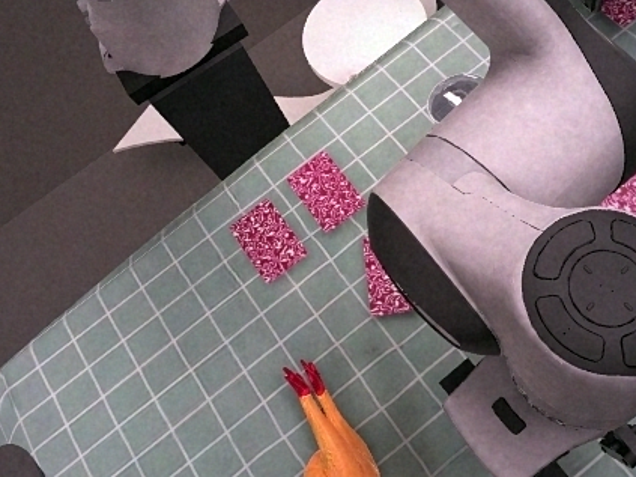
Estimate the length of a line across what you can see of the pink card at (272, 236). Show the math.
Physical size ≈ 5.6 cm
Edges: (248, 255), (288, 225)
Size in pixels = √((288 − 248)² + (255 − 225)²) = 50 px
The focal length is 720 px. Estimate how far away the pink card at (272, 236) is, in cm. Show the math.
Depth = focal length × physical size ÷ size in pixels = 720 × 5.6 ÷ 50 = 80.6 cm
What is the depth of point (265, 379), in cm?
74.8
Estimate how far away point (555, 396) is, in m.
0.333
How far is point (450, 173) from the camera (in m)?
0.368
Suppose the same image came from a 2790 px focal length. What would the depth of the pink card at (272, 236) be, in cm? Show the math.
Depth = focal length × physical size ÷ size in pixels = 2790 × 5.6 ÷ 50 = 312.5 cm
